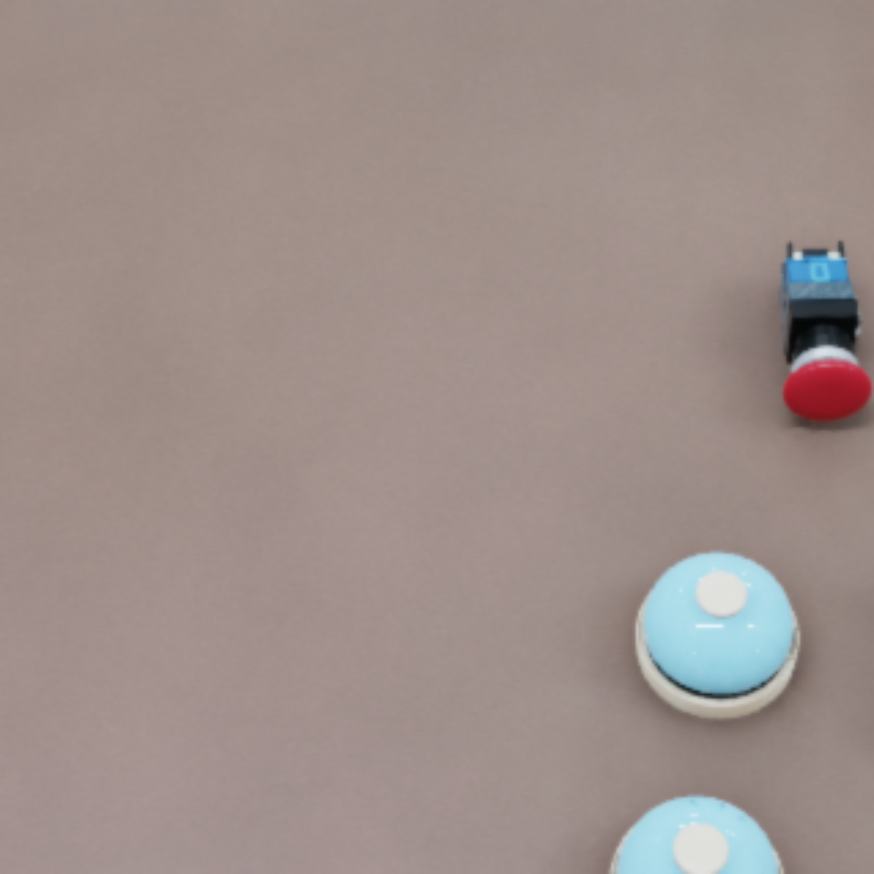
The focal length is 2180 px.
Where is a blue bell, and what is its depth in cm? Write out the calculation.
Location: (702, 628)
Edge pixels: (635, 635), (799, 635)
Apparent size = 799 − 635 = 164 px
Actual size ≈ 6.6 cm
Depth = focal length × actual size ÷ apparent size = 2180 × 6.6 ÷ 164 = 87.7 cm
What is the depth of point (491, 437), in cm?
95.2
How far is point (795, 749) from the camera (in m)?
0.858
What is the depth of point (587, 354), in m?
0.977
